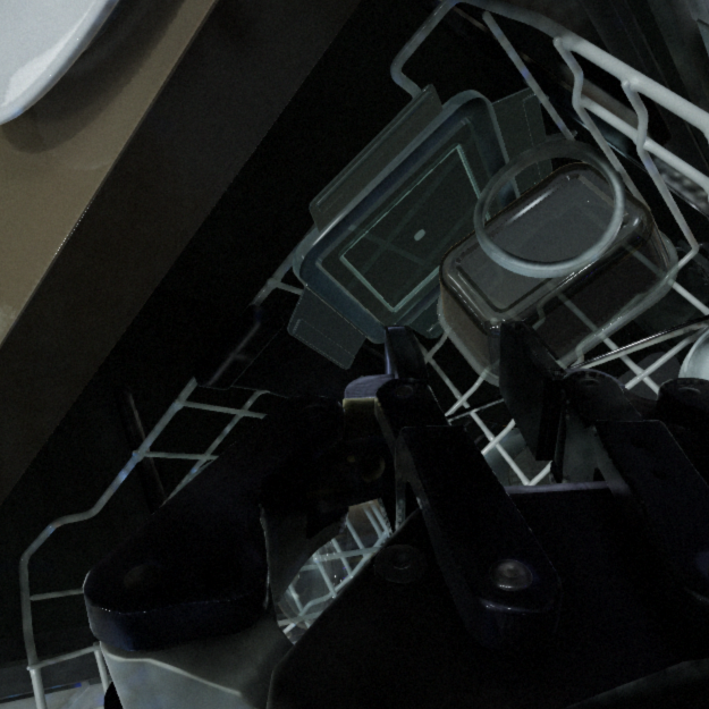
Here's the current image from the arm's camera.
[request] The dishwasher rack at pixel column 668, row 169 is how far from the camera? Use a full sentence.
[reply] From where the picture was taken, the dishwasher rack at pixel column 668, row 169 is about 14.0 inches away.
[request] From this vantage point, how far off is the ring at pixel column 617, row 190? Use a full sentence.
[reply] The ring at pixel column 617, row 190 has a depth from the camera of 13.6 inches.
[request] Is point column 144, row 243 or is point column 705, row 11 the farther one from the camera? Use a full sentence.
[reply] Comparing how far point column 144, row 243 and point column 705, row 11 are from the camera, the farther is point column 705, row 11.
